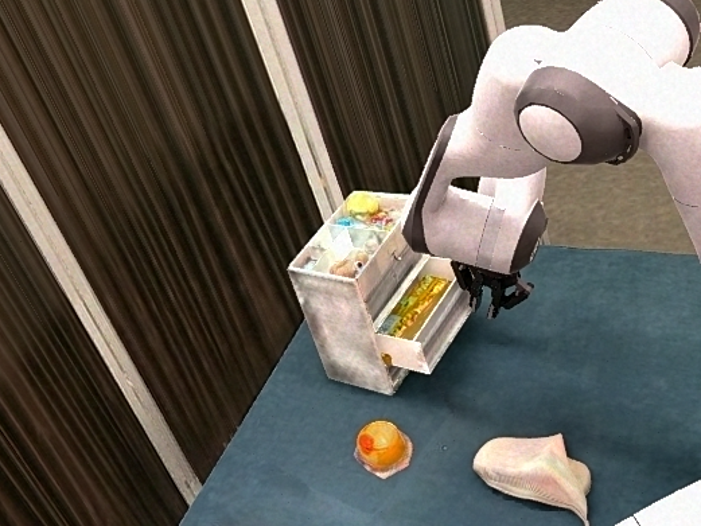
the orange jelly width, estimated (feet): 0.3
lens-to-orange jelly distance (feet): 4.7
the orange jelly near (385, 456) → the pale cloth near (520, 476) length (feet): 0.7
